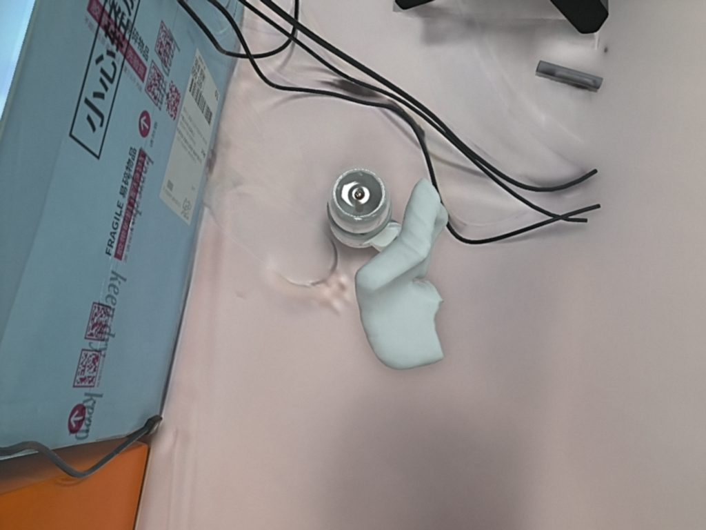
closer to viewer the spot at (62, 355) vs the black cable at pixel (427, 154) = The spot at (62, 355)
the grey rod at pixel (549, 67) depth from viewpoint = 21 inches
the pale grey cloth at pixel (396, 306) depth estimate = 18 inches
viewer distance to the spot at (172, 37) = 16 inches
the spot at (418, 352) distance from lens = 18 inches
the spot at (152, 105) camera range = 15 inches
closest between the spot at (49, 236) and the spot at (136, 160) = The spot at (49, 236)
